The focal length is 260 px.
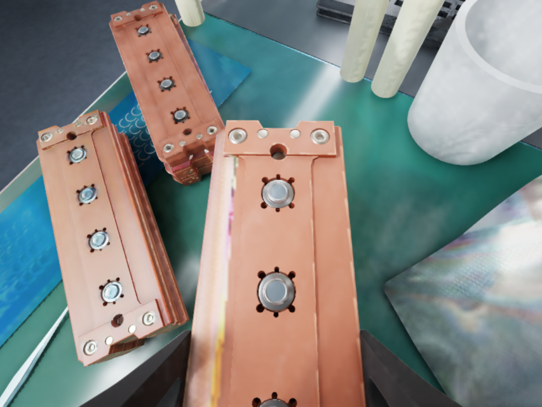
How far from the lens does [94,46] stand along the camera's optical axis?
1.446m

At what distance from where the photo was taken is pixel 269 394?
0.280ft

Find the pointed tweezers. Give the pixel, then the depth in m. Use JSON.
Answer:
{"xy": [19, 376], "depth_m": 0.206}

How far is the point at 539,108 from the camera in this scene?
0.167 metres

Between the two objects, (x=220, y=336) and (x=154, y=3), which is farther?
(x=154, y=3)

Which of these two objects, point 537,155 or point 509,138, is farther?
point 537,155

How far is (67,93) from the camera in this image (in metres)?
1.335

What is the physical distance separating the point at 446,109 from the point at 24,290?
1.252 ft

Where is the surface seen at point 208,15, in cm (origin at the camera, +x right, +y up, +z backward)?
(-8.0, 24.6, -35.0)

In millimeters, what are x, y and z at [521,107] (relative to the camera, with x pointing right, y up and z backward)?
(169, 65, -170)

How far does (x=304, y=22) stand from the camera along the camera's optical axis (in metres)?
0.335

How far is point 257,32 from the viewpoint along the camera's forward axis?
1.093 ft

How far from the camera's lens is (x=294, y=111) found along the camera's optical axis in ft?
0.936

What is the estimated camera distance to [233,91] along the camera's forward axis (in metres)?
0.301

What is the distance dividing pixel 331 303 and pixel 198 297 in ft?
0.162

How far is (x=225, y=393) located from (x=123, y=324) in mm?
119

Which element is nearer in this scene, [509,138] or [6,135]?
[509,138]

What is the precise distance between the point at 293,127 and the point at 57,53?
1.780 metres

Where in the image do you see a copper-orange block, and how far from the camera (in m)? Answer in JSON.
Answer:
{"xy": [141, 45], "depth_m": 0.268}
